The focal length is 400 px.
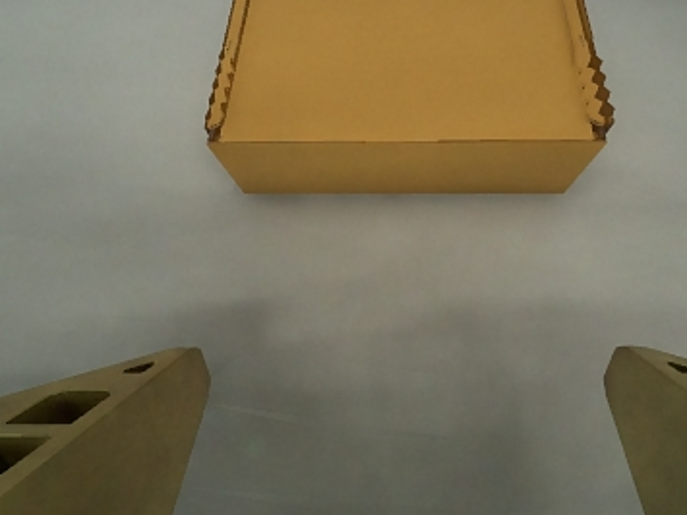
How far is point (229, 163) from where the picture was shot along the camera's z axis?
16.4cm

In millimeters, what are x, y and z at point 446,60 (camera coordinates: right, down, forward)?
(41, -78, 152)

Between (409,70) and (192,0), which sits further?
(192,0)

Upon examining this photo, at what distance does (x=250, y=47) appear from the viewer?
6.56 inches

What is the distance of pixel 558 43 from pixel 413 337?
13.0 centimetres

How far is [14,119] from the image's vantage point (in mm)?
224

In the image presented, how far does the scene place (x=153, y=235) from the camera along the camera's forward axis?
0.187 m

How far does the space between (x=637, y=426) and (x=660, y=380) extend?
0.014 meters

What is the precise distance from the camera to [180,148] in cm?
20.4

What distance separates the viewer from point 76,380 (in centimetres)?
8.0

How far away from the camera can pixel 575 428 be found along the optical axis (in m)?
0.135

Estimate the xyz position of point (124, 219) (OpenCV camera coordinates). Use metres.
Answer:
(-0.098, -0.018, 0.192)

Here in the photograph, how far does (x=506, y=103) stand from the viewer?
0.141m

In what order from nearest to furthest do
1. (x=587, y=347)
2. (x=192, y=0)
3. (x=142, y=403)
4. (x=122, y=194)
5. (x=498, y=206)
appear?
(x=142, y=403), (x=587, y=347), (x=498, y=206), (x=122, y=194), (x=192, y=0)

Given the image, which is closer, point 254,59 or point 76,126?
point 254,59

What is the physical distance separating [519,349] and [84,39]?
0.284 metres

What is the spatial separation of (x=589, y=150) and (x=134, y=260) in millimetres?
190
